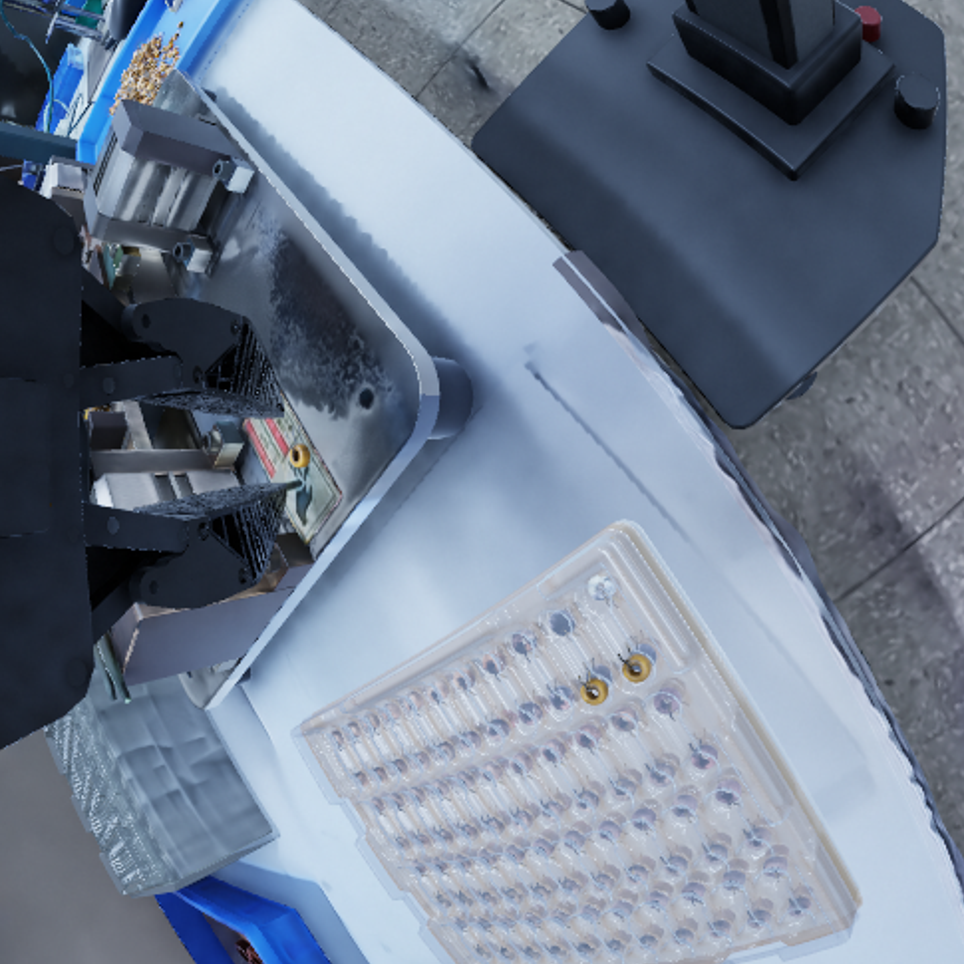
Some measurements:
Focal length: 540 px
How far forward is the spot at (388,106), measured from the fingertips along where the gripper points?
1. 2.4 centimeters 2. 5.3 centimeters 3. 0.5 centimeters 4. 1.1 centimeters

2

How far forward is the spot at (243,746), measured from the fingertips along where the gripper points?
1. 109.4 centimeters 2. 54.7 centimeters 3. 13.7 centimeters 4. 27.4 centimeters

3

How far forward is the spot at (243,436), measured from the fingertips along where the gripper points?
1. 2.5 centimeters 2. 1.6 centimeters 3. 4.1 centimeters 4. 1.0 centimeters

3

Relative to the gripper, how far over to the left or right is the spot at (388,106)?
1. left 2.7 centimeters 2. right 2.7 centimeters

2

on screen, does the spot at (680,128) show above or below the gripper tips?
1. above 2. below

1

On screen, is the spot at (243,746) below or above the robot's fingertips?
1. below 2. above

1

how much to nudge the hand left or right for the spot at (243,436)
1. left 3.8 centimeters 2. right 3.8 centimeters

1

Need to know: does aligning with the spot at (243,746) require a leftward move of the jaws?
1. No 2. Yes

2

